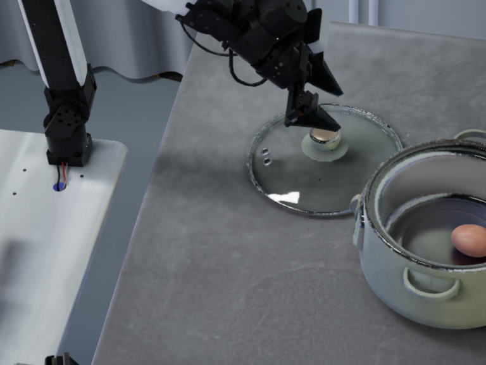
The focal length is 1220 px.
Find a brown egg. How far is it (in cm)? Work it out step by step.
Location: (463, 234)
Opposite edges: (468, 224), (468, 255)
Size in the image = 255 - 224 = 31 px
Physical size: about 4.1 cm
Depth = focal length * physical size / size in the image = 1220 * 4.1 / 31 = 161.4 cm
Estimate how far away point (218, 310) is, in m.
1.675
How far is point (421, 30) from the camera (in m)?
2.905
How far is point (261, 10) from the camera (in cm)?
164.3
